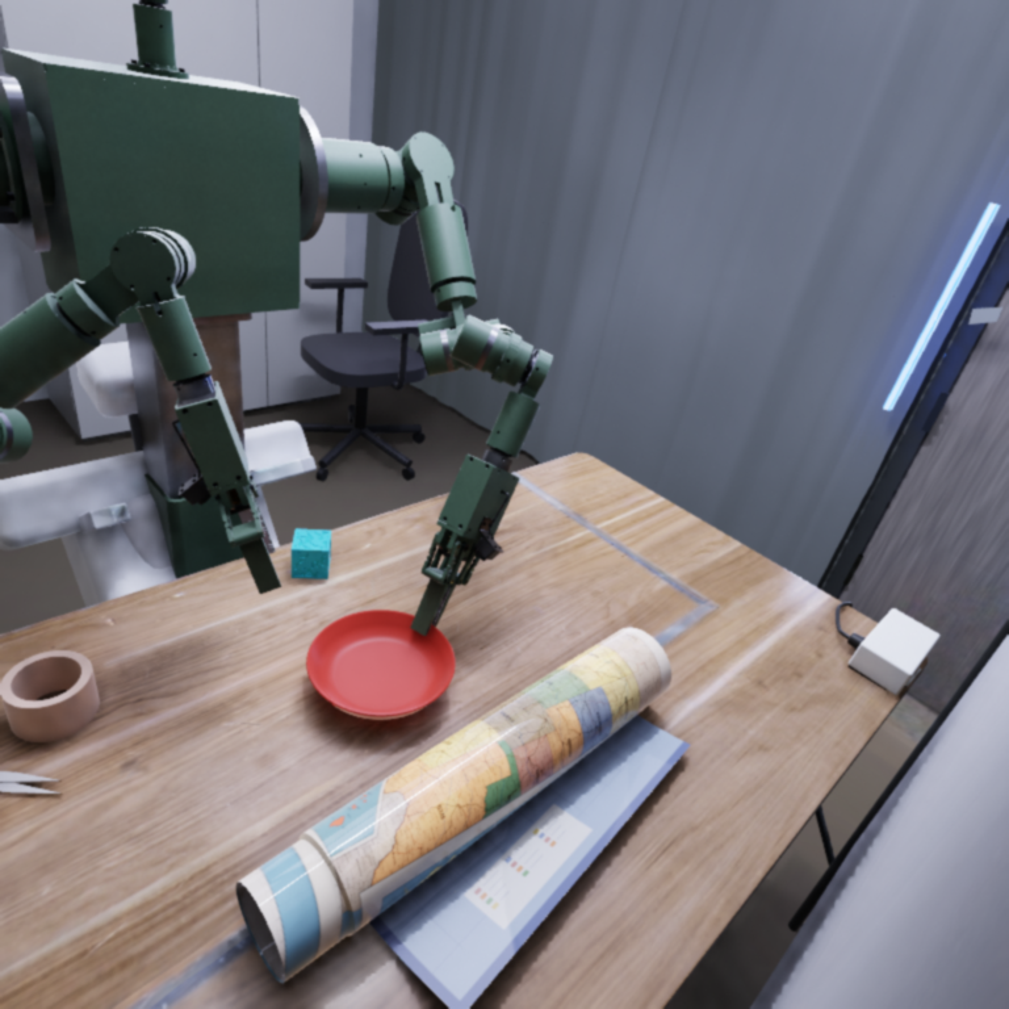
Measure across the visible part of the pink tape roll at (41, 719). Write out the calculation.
Actual size ≈ 9.1 cm
Opposite edges: (39, 654), (60, 738)
Apparent size = √((60 − 39)² + (738 − 654)²) = 87 px
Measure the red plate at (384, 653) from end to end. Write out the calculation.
Actual size ≈ 17.1 cm
Opposite edges: (306, 664), (455, 664)
Apparent size = 455 − 306 = 149 px
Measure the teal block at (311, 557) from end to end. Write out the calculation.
Actual size ≈ 6.9 cm
Opposite edges: (311, 529), (311, 577)
Apparent size = 577 − 529 = 48 px
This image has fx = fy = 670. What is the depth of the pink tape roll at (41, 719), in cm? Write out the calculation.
Depth = focal length × actual size ÷ apparent size = 670 × 9.1 ÷ 87 = 70.1 cm
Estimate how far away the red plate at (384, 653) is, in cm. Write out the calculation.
Depth = focal length × actual size ÷ apparent size = 670 × 17.1 ÷ 149 = 76.9 cm
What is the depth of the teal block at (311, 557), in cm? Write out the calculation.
Depth = focal length × actual size ÷ apparent size = 670 × 6.9 ÷ 48 = 96.3 cm
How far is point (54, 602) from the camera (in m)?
2.005
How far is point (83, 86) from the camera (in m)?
0.739
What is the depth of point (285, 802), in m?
0.662
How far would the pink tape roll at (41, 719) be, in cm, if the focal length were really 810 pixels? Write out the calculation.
Depth = focal length × actual size ÷ apparent size = 810 × 9.1 ÷ 87 = 84.7 cm
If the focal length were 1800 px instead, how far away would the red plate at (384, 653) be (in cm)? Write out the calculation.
Depth = focal length × actual size ÷ apparent size = 1800 × 17.1 ÷ 149 = 206.6 cm
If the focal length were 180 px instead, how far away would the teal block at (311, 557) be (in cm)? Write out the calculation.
Depth = focal length × actual size ÷ apparent size = 180 × 6.9 ÷ 48 = 25.9 cm
